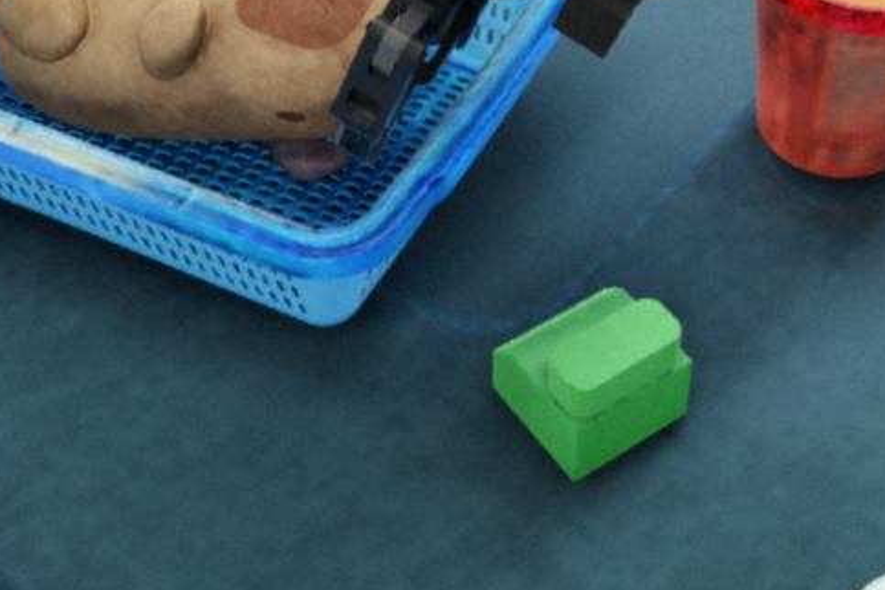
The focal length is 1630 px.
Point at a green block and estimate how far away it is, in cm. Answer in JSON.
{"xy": [605, 358], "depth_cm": 67.6}
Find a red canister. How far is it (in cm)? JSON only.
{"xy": [874, 112], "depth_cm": 80.0}
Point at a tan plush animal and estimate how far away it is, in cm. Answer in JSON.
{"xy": [224, 30], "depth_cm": 75.1}
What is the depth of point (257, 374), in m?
0.731
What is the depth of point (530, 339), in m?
0.706
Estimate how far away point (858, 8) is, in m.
0.742
